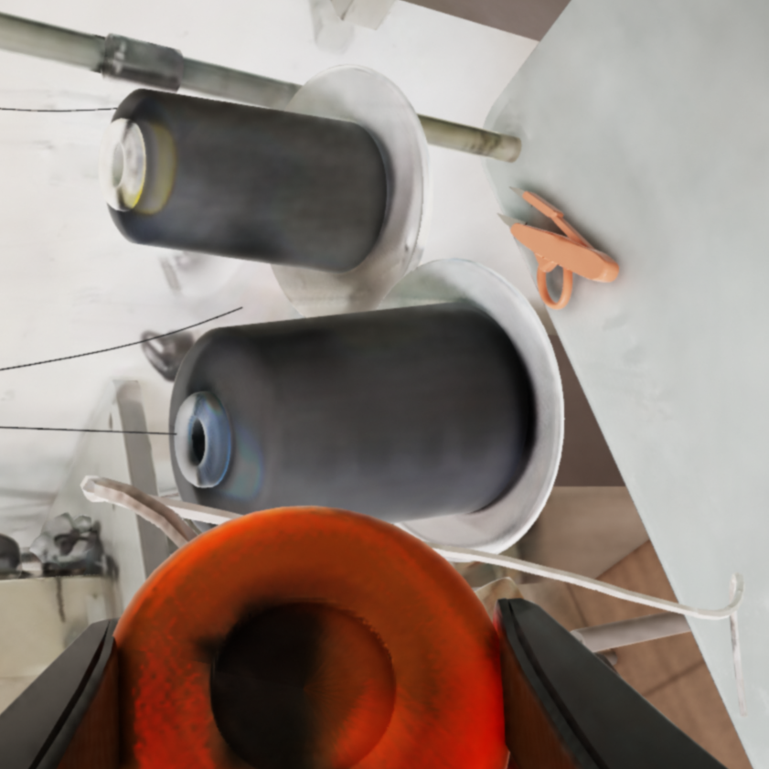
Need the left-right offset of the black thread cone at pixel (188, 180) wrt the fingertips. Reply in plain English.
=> For the black thread cone at pixel (188, 180): 0.039 metres to the left.
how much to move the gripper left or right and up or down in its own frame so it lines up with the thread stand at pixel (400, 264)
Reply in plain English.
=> In the gripper's frame, pointing the fingers straight at the thread stand at pixel (400, 264) calls for a shift of 0.056 metres to the right and 0.097 metres down.
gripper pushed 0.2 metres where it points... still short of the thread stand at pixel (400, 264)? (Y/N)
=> Y
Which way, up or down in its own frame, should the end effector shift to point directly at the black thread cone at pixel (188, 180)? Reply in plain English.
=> For pointing at the black thread cone at pixel (188, 180), the required vertical shift in the gripper's frame is down.
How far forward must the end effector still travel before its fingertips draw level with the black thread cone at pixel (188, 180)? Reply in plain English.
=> 0.312 metres.
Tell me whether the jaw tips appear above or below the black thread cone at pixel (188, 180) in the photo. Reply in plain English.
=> The jaw tips appear below the black thread cone at pixel (188, 180) in the photo.
